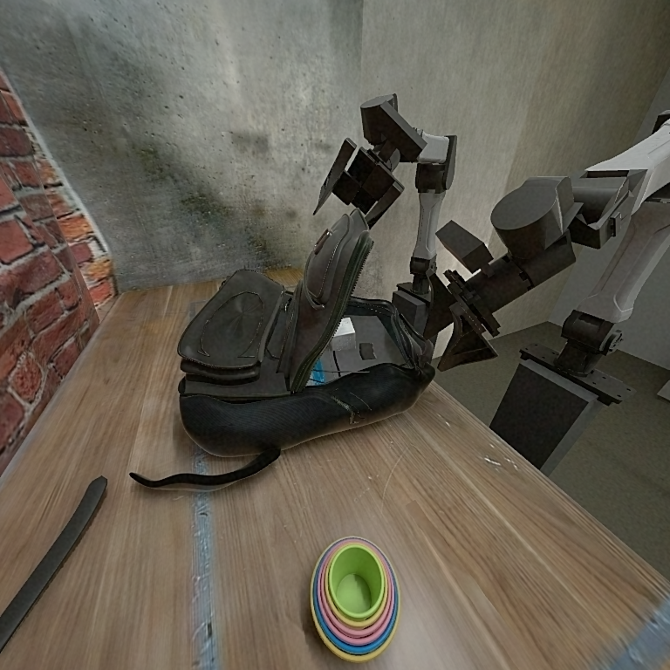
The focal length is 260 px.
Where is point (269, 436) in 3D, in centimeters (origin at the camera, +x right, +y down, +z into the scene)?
(-9.1, 14.1, 35.6)

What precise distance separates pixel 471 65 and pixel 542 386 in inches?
56.46

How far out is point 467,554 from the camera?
30.2 centimetres

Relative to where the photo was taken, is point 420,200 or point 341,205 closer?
point 420,200

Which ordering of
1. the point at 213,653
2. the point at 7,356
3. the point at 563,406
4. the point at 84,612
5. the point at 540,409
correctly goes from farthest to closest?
the point at 540,409 → the point at 563,406 → the point at 7,356 → the point at 84,612 → the point at 213,653

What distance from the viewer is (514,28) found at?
3.747ft

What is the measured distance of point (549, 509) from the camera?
0.343 meters

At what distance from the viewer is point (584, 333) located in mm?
506

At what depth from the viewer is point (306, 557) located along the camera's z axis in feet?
0.985

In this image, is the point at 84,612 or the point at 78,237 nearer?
the point at 84,612

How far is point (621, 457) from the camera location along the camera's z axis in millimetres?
1341

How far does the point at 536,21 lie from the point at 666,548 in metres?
2.309

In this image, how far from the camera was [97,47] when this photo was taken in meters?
0.704

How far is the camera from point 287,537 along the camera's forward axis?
31.6 cm

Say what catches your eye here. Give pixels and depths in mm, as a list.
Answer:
- pink cup (326,605): 222 mm
- yellow cup (364,624): 209 mm
- blue cup (351,650): 210 mm
- green cup (352,600): 255 mm
- black backpack (243,399): 359 mm
- yellow cylinder (378,652): 213 mm

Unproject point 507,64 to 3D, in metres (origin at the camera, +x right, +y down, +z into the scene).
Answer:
(0.811, -1.271, 1.207)

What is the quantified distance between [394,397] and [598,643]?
0.298 m

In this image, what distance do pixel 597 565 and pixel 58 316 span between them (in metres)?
1.007
